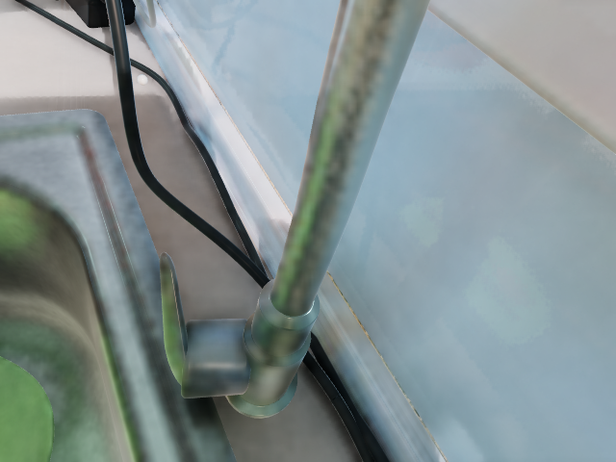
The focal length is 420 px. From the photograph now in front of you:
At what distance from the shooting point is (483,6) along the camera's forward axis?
10.1 cm

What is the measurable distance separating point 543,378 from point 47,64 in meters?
0.46

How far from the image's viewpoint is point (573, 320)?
14.1 centimetres

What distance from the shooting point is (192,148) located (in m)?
0.37

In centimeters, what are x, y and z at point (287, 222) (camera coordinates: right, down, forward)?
(-1.4, -0.6, 29.4)

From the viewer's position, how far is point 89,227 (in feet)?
0.97

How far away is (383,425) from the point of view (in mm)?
230

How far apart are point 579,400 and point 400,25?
0.14m

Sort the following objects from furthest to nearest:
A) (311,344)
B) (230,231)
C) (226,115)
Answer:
(226,115)
(230,231)
(311,344)

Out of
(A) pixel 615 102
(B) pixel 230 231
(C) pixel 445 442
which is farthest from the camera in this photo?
(B) pixel 230 231

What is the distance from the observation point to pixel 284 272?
16.2 cm

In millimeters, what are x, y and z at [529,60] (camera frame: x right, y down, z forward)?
(50, -38, 95)

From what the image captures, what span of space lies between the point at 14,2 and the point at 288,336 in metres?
0.50

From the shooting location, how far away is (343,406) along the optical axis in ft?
0.79

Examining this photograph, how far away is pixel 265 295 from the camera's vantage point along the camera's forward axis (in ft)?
0.60

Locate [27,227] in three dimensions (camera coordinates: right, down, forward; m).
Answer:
(-0.221, -0.003, 0.333)

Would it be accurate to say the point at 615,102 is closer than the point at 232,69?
Yes

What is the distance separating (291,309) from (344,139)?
0.289 ft

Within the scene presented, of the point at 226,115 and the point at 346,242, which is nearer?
the point at 346,242

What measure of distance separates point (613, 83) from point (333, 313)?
194 millimetres

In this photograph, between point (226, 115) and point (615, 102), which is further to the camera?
point (226, 115)

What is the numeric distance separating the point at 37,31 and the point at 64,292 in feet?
0.89

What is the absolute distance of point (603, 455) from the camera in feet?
0.47
